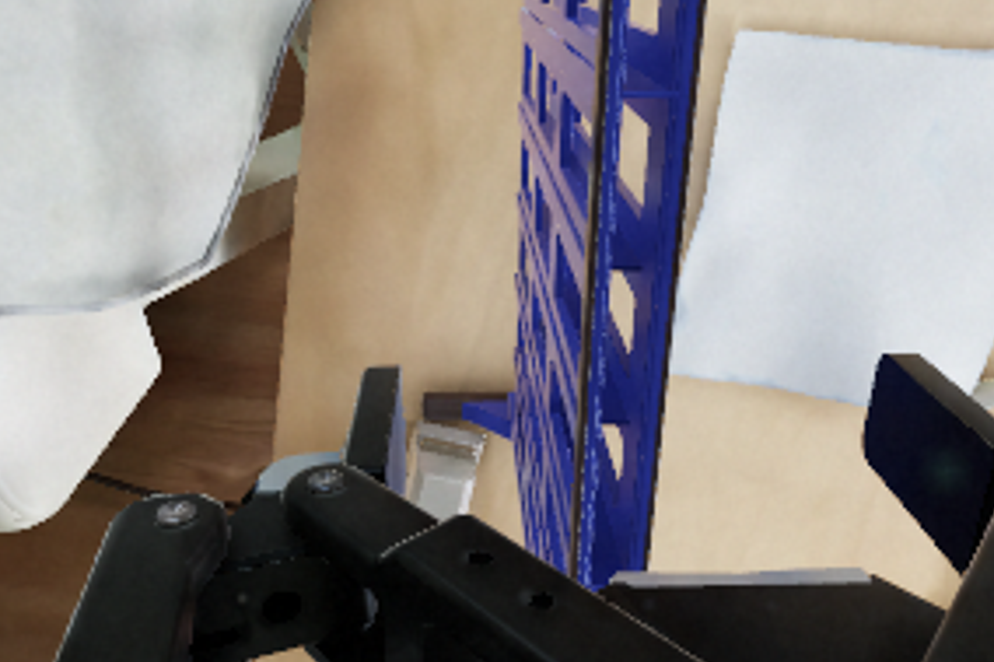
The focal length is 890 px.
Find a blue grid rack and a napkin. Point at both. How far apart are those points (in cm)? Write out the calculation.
Blue grid rack: at (568, 348), depth ≈ 20.5 cm
Napkin: at (799, 218), depth ≈ 40.7 cm
Gap in the image plane ≈ 14.4 cm
Depth gap = 40.7 - 20.5 = 20.2 cm
Total distance = √(gap in the image plane² + depth gap²) = √(14.4² + 20.2²) = 24.8 cm
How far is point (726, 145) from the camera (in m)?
0.390
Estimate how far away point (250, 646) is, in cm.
11.5
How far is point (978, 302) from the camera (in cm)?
42.5
